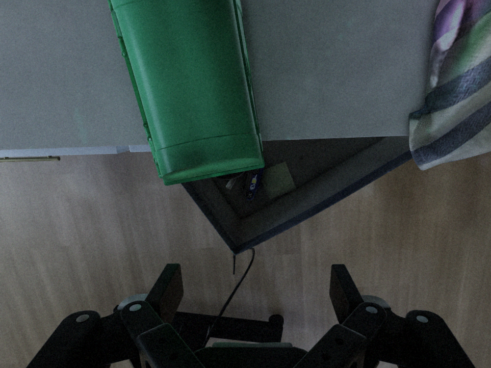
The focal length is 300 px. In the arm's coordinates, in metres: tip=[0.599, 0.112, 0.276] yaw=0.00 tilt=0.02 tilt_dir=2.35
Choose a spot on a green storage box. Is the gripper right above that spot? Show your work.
Green storage box: at (211, 109)
Spot straight below the gripper: (261, 173)
Gap right in the picture ≈ -0.028 m
Gap up in the picture ≈ 0.094 m
Picture right, in the arm's axes = (cos(yaw), sin(yaw)) = (cos(0.00), sin(0.00)) = (1.000, 0.000)
Picture up, in the arm's axes = (-sin(yaw), cos(yaw)) = (0.000, 1.000)
Move = gap right · picture right + gap up · picture up = -0.028 · (1.000, 0.000) + 0.094 · (0.000, 1.000) = (-0.028, 0.094) m
Goal = tip + move = (0.599, 0.112) + (-0.028, 0.094) = (0.571, 0.206) m
Length of the move = √((-0.028)² + 0.094²) = 0.098 m
Lined up (within 0.02 m)? 0.098 ≥ 0.02, so no
